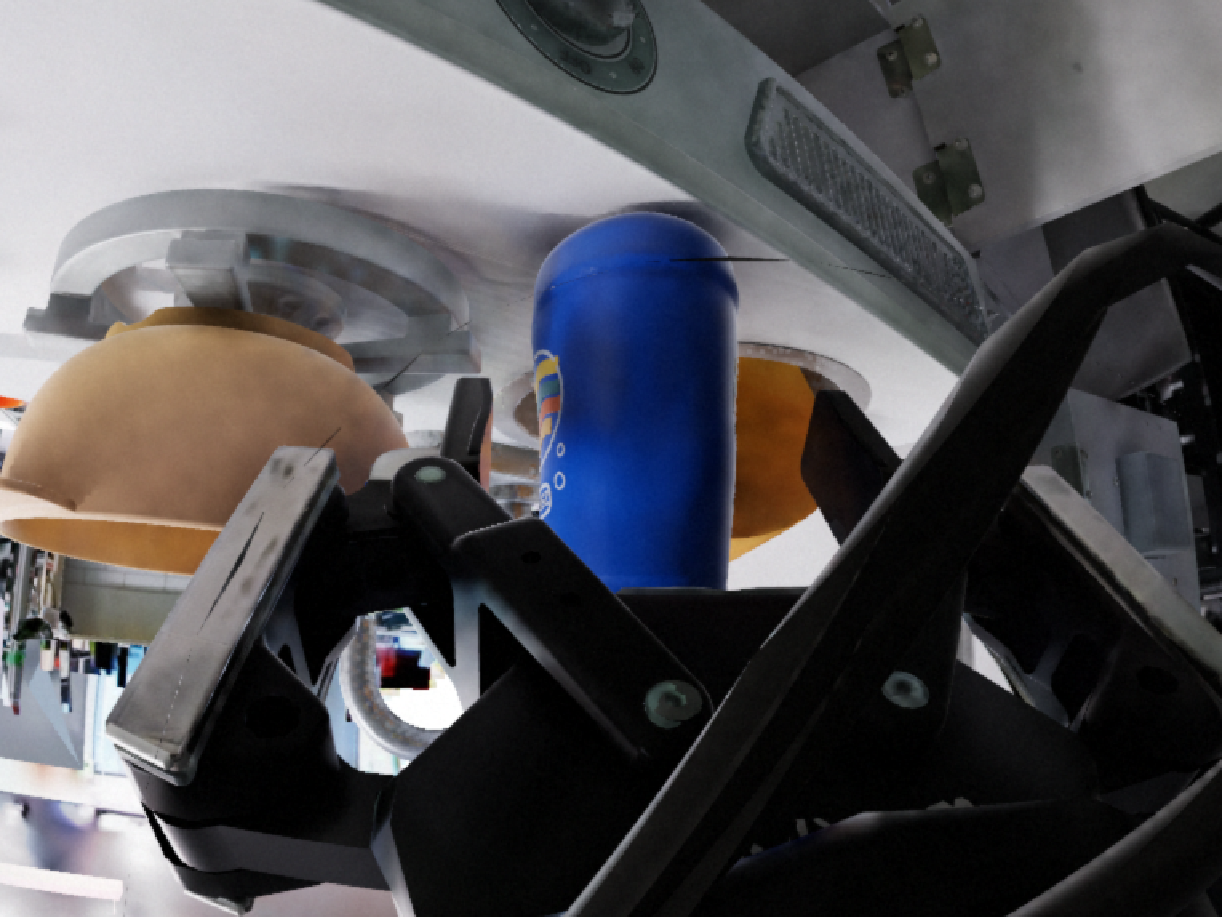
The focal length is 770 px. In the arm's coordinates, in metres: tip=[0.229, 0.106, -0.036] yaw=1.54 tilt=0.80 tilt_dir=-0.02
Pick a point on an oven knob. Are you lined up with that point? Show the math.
Oven knob: pixel (599, 7)
Where the gripper would land if lowered straight down: (642, 221)
Gap right in the image: about -0.013 m
Gap up in the image: about 0.036 m
Image right, in the arm's axes = (cos(yaw), sin(yaw)) = (cos(1.54), sin(1.54)) = (0.031, 1.000)
Image up, in the arm's axes = (-sin(yaw), cos(yaw)) = (-1.000, 0.031)
Move = gap right * image right + gap up * image up = -0.013 * (0.031, 1.000) + 0.036 * (-1.000, 0.031) = (-0.036, -0.012) m
Goal = tip + move = (0.229, 0.106) + (-0.036, -0.012) = (0.193, 0.094) m
Length of the move = sqrt((-0.036)^2 + (-0.012)^2) = 0.038 m
Lined up (within 0.02 m)? 0.038 >= 0.02, so no
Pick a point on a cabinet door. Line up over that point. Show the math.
Cabinet door: pixel (1082, 64)
Where the gripper would land if lowered straight down: (642, 221)
Gap right in the image: about 0.252 m
Gap up in the image: about -0.063 m, after correcting for the viewing angle (in raw pixels, the point is above the landing spot)
Image right, in the arm's axes = (cos(yaw), sin(yaw)) = (cos(1.54), sin(1.54)) = (0.031, 1.000)
Image up, in the arm's axes = (-sin(yaw), cos(yaw)) = (-1.000, 0.031)
Move = gap right * image right + gap up * image up = 0.252 * (0.031, 1.000) + (-0.063) * (-1.000, 0.031) = (0.071, 0.250) m
Goal = tip + move = (0.229, 0.106) + (0.071, 0.250) = (0.300, 0.356) m
Length of the move = sqrt(0.071^2 + 0.250^2) = 0.260 m
Lined up before the move (within 0.02 m)? 0.260 >= 0.02, so no
